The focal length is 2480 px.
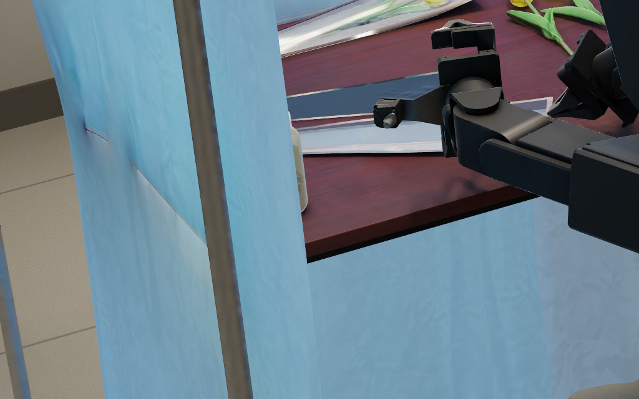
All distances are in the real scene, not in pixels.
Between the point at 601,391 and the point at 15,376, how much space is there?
3.021ft

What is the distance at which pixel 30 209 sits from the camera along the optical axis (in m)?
4.55

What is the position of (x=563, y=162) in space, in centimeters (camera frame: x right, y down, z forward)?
(24.0, -3.7, 244.0)

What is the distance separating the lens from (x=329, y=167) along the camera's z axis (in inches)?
111.49

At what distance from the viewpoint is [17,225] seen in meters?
4.50

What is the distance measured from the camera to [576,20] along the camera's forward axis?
3149 mm

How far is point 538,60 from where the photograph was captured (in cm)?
304.5

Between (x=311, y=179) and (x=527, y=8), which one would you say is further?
(x=527, y=8)

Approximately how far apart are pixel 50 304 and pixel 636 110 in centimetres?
166.0

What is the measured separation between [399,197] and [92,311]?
1512mm

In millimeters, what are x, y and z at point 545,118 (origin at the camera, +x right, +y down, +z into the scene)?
(230, -82, 2532)

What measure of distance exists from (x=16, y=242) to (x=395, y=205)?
5.970 feet

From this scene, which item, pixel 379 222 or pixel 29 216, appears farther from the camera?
pixel 29 216

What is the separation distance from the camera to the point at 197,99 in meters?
2.20

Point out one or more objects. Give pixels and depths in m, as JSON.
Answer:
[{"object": "yellow tulip", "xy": [535, 24], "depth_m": 3.127}]

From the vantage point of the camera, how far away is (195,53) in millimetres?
2184

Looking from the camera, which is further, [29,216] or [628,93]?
[29,216]

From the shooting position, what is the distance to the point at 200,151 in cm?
222.7
